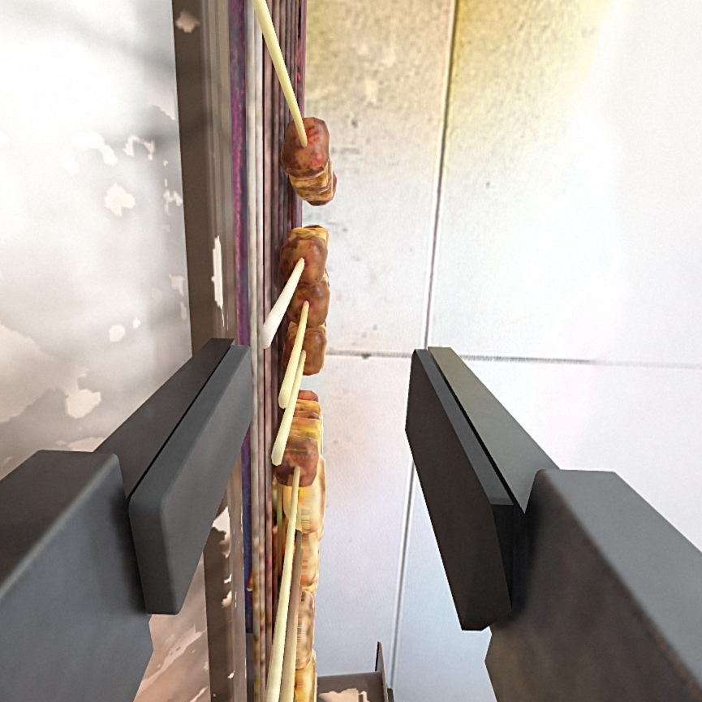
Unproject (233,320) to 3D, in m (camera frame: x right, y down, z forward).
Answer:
(-0.045, -0.011, 0.164)

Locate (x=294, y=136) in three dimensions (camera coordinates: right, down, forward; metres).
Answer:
(-0.025, -0.092, 0.192)

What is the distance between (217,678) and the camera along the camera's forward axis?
0.568 ft

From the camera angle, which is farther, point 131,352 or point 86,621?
point 131,352

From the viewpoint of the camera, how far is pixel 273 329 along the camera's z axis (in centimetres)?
9.6

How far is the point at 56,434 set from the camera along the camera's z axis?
0.371ft

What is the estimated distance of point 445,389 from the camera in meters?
0.06

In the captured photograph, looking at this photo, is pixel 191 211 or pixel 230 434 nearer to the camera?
pixel 230 434

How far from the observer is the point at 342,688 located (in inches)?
15.20

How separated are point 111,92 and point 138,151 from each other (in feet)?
0.05

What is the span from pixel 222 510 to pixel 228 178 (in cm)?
12.0

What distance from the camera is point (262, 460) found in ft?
0.57

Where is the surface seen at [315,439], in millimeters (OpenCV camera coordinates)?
(-17, 42, 204)

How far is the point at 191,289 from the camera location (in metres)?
0.14

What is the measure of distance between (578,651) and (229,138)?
0.17 metres

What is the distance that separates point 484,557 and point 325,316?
172 mm

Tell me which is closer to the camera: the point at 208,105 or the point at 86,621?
the point at 86,621

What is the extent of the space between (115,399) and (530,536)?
0.12m

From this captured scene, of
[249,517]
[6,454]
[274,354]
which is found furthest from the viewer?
[249,517]

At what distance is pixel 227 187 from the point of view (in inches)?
6.00

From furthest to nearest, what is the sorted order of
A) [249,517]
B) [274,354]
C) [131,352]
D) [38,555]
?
[249,517]
[274,354]
[131,352]
[38,555]

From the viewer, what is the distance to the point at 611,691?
0.99 inches
